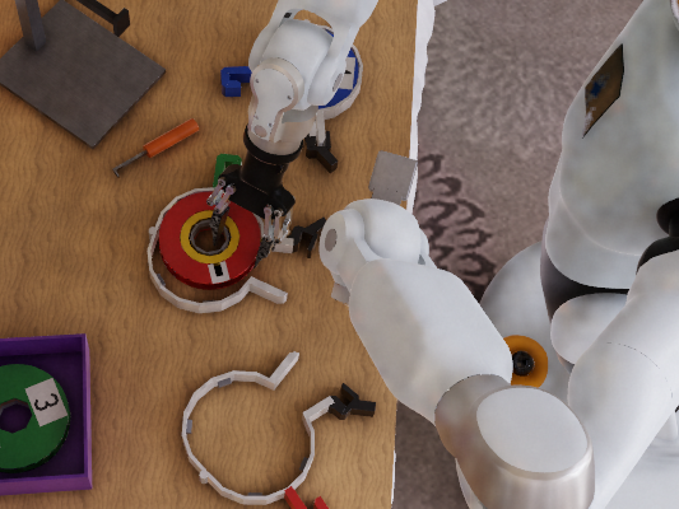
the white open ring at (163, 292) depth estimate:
5 ft
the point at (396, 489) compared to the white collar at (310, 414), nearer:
the white collar at (310, 414)
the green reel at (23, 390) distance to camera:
5 ft
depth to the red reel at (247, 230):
5 ft
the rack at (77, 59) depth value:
6 ft
